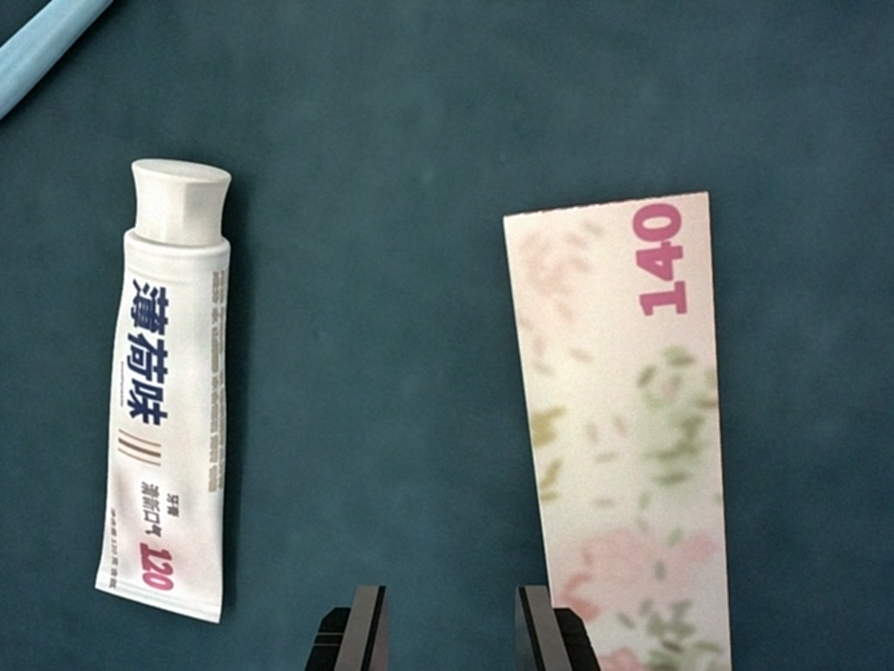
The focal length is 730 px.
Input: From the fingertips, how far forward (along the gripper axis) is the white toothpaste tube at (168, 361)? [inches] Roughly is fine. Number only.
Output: 3
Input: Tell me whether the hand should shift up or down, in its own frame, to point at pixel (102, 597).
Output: down
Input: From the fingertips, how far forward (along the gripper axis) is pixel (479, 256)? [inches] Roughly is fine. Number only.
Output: 4
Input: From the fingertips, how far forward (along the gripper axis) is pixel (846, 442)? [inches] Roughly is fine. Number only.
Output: 4
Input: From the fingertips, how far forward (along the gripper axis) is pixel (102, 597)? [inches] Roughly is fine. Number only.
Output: 5
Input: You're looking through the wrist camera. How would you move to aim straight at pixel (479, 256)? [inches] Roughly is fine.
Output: 0 to the right / 3 up
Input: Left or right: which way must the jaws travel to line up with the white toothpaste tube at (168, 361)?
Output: left
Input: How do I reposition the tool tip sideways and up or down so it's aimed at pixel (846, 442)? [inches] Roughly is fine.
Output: 5 to the right / 1 up
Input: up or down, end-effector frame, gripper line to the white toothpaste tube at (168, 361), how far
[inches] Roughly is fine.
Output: 2 up
